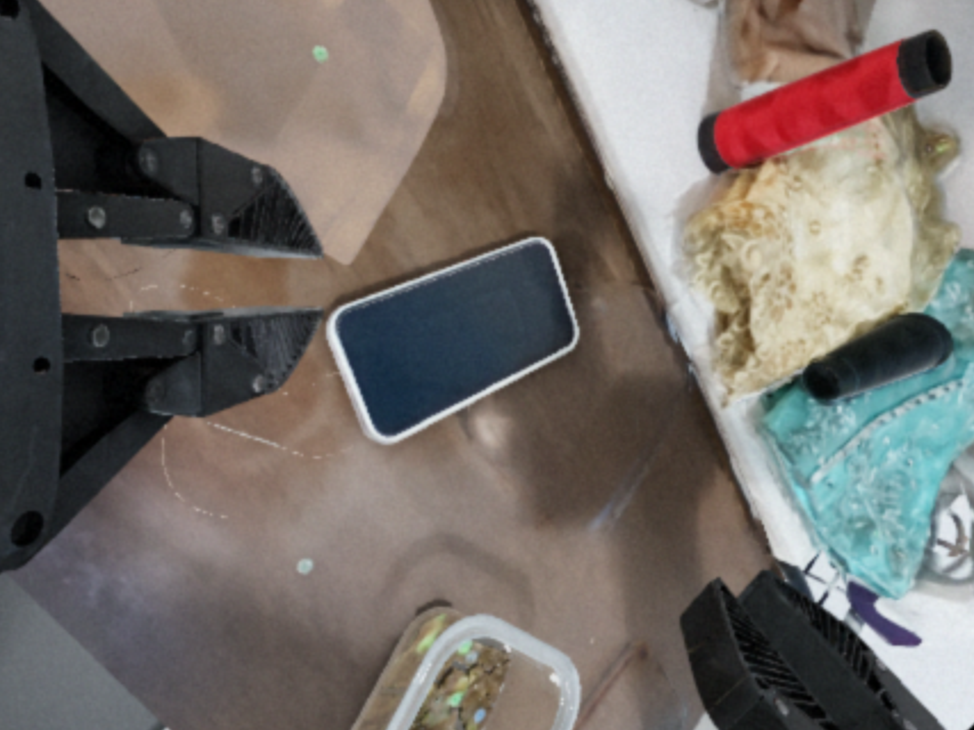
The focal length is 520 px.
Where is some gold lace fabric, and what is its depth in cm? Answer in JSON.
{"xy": [824, 217], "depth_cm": 36.7}
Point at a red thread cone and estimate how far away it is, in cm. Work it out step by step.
Position in the image: (776, 122)
Opposite edges: (814, 73), (836, 131)
Size in the image = sqrt((836 - 814)**2 + (131 - 73)**2) = 62 px
Actual size ~ 3.6 cm
Distance from the camera = focal length * actual size / size in the image = 520 * 3.6 / 62 = 30.2 cm
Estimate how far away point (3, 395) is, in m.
0.07
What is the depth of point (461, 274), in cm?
31.1
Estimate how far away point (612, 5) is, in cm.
32.9
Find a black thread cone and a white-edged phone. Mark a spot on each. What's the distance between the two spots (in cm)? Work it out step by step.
Black thread cone: pixel (874, 347), depth ~ 36.7 cm
White-edged phone: pixel (398, 386), depth ~ 28.9 cm
Offset across the image ~ 32.5 cm
Depth offset = 36.7 - 28.9 = 7.8 cm
Distance = sqrt(offset across the image**2 + depth offset**2) = sqrt(32.5**2 + 7.8**2) = 33.4 cm
